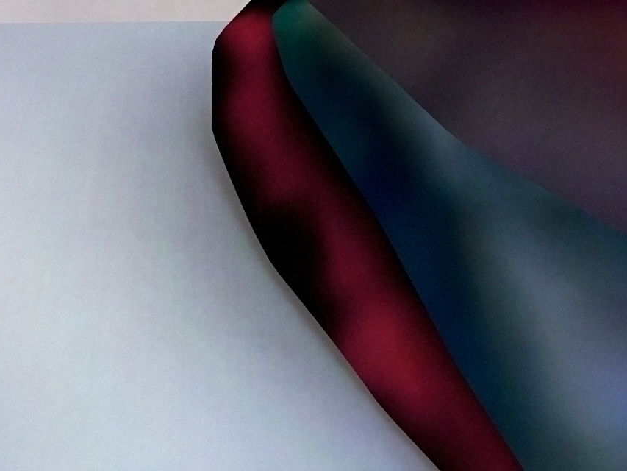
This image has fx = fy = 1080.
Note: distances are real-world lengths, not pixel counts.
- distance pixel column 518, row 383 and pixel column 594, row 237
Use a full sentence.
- The vector from pixel column 518, row 383 to pixel column 594, row 237 has a length of 38 mm.
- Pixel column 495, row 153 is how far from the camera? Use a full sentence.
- Pixel column 495, row 153 is at a depth of 212 mm.
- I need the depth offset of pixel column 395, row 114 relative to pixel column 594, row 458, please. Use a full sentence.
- The difference in camera distance, pixel column 395, row 114 minus pixel column 594, row 458, is 84 mm.
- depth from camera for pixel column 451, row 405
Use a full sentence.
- Pixel column 451, row 405 lies at roughly 215 mm from the camera.
